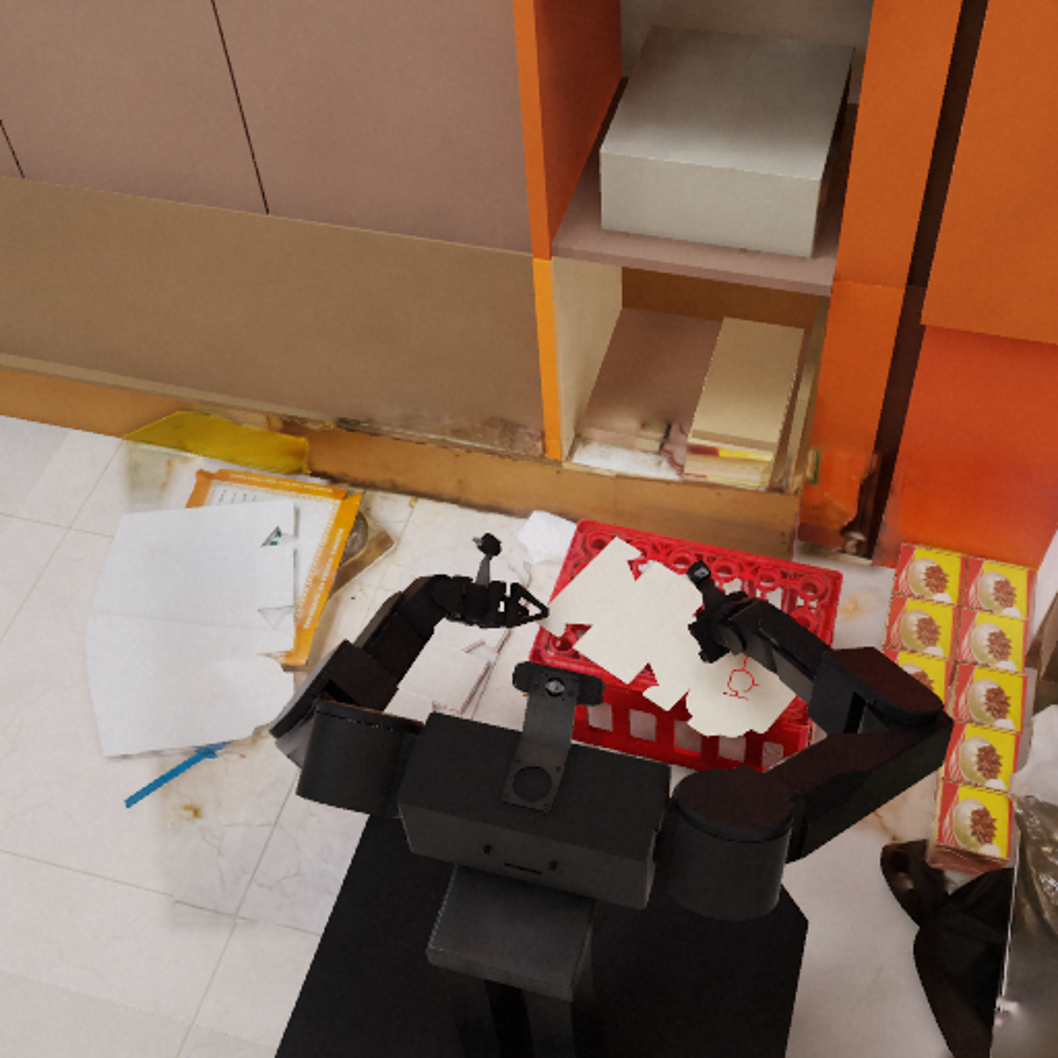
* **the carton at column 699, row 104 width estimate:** 0.3 m
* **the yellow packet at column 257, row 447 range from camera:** 2.6 m
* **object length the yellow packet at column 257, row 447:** 0.3 m
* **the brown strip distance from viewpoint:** 2.5 m
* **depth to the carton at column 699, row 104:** 2.0 m
